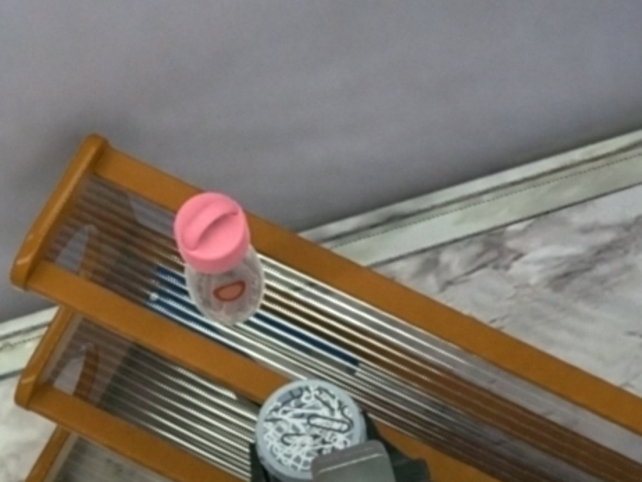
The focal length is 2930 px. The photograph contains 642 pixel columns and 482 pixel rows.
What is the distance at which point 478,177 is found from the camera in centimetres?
217.7

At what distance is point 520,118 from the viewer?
2.09m

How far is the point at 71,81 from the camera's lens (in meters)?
1.79

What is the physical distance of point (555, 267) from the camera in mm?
2112

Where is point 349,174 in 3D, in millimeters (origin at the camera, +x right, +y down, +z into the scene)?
(20, -47, 2086)

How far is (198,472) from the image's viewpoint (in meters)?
1.91

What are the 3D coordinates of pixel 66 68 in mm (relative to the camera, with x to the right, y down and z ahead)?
(-154, -104, 1773)

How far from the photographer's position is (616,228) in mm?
2119

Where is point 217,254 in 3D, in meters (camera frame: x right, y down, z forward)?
(-0.060, 0.008, 1.691)

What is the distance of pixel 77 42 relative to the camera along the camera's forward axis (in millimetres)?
1744

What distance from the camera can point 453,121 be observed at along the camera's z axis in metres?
2.05

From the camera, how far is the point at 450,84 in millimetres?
1984
